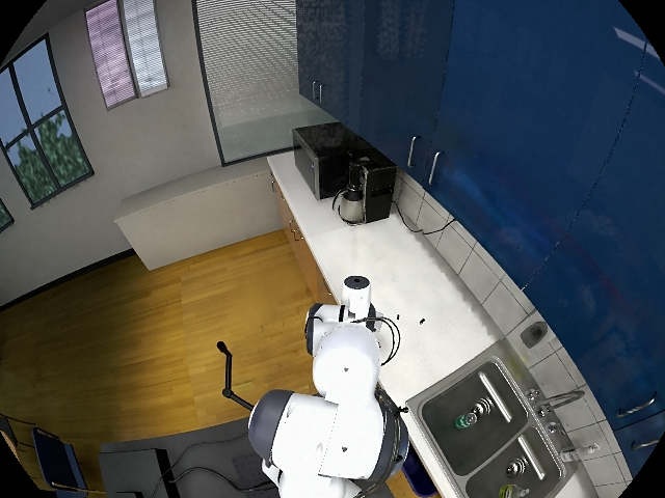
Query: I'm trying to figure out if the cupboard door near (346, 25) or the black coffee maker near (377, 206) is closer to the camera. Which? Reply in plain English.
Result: It's the cupboard door.
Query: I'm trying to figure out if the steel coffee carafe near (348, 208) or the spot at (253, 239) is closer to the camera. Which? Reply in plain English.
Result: It's the steel coffee carafe near (348, 208).
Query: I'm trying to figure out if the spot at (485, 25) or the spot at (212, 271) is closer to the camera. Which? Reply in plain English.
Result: It's the spot at (485, 25).
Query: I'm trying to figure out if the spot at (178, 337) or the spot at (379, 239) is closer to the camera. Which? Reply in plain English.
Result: It's the spot at (379, 239).
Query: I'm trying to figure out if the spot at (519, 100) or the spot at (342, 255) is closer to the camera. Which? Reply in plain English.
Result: It's the spot at (519, 100).
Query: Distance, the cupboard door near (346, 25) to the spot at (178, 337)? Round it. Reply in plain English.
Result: Close to 239cm.
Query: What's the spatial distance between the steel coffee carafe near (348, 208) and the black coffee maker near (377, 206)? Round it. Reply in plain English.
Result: About 16cm, straight-line.
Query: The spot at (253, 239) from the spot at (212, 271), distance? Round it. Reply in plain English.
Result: approx 54cm
